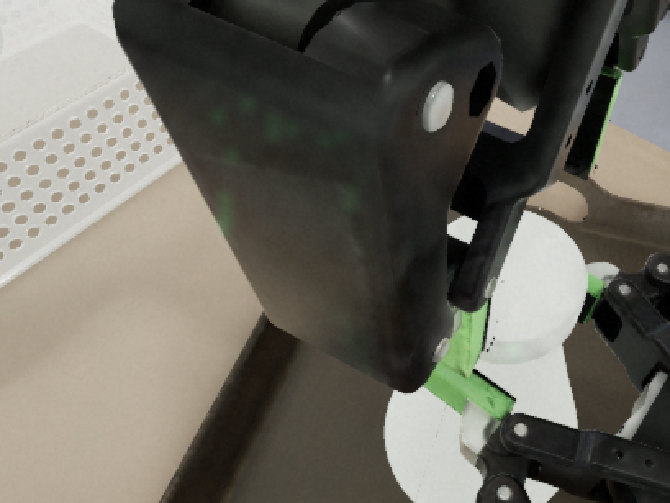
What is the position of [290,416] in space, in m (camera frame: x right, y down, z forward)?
(-0.019, 0.098, 0.344)

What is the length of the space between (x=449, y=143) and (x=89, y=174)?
48.0cm

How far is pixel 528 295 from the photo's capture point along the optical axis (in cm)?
15.9

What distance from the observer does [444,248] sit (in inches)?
2.59

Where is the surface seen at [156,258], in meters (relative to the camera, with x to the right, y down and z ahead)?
(-0.108, 0.006, 0.439)

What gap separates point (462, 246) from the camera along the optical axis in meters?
0.097

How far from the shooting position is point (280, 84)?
0.046 meters

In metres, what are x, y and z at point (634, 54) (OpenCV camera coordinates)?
(0.076, -0.051, 0.126)

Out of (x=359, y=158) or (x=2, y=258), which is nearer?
(x=359, y=158)

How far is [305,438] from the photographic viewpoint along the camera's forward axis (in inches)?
13.17

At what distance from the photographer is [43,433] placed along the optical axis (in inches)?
14.75

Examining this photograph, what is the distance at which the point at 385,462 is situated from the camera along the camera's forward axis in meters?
0.315

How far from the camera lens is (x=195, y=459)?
0.320 m

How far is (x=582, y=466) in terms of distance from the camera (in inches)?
5.69

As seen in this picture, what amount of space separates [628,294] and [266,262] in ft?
0.491

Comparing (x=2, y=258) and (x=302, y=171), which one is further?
(x=2, y=258)

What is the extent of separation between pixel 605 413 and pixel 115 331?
0.311 m

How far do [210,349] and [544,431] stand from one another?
26.7cm

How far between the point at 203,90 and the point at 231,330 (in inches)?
13.78

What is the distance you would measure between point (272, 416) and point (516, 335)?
0.735ft
